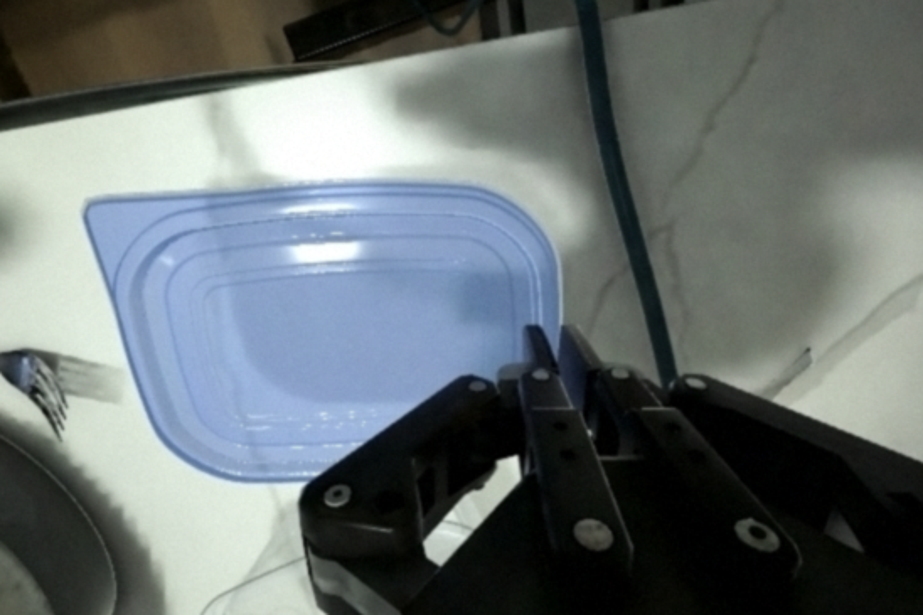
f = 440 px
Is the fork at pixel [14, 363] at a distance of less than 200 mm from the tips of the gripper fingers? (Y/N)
N
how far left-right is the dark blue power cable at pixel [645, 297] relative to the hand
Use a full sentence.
The horizontal offset in the image from the tool tip to the dark blue power cable at pixel [645, 297] is 4.7 cm to the right.
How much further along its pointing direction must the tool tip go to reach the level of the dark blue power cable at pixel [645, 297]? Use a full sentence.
Looking down the gripper's axis, the fingertips are behind the dark blue power cable at pixel [645, 297] by 3.0 cm.
